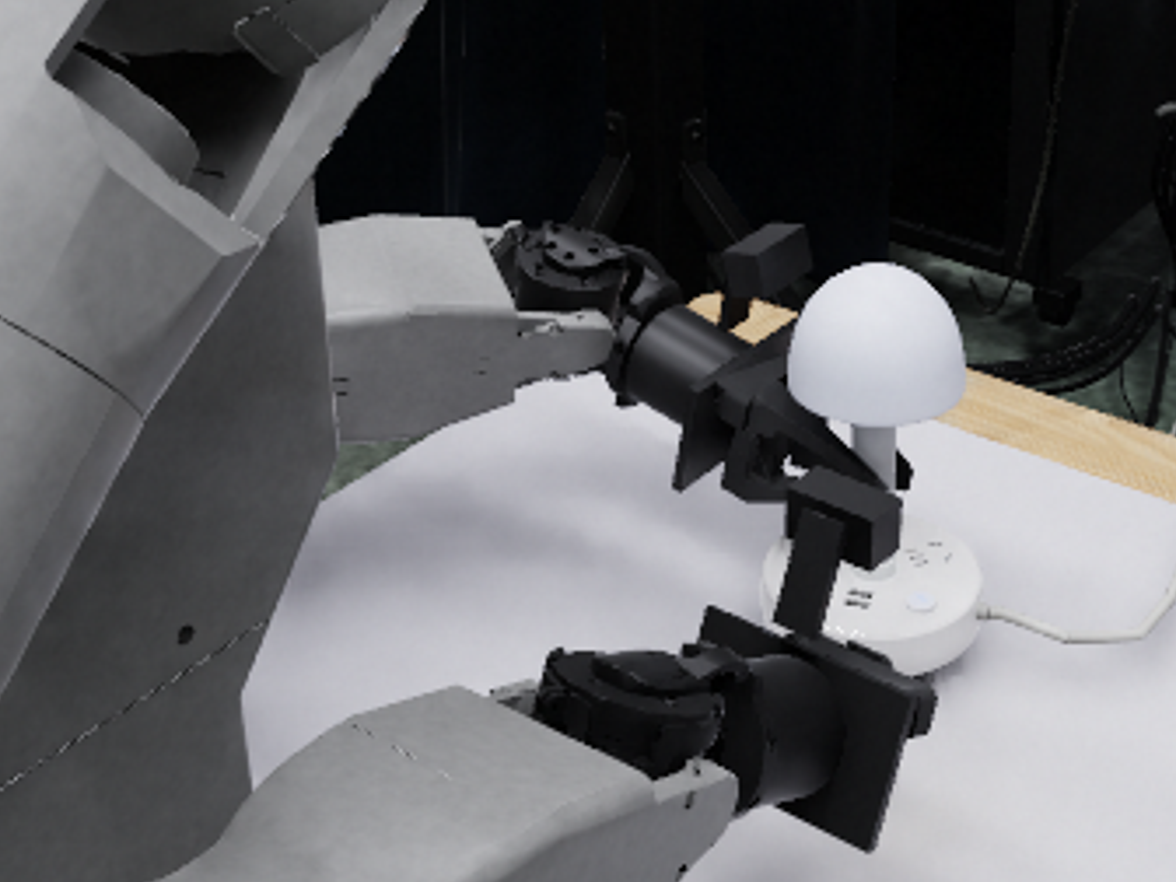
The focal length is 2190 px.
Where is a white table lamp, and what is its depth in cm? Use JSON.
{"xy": [901, 334], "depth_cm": 104.4}
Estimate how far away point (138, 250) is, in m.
0.476
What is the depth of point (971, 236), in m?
2.709
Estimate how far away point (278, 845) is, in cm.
65.9
